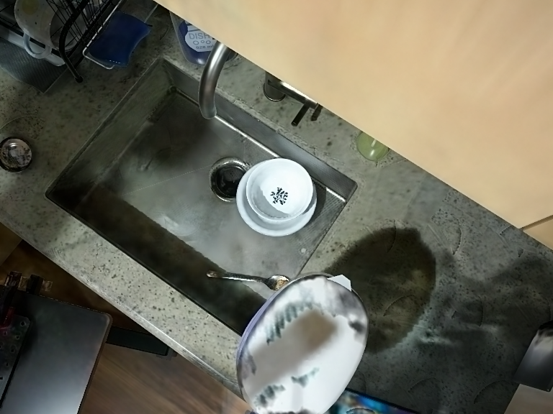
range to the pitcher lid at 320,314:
69.1 centimeters
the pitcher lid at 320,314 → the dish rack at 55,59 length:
76.8 centimeters
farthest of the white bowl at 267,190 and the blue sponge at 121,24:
the white bowl
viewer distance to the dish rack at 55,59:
102.2 centimeters
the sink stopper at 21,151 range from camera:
101.8 centimeters
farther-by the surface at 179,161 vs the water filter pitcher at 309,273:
45.4 centimeters
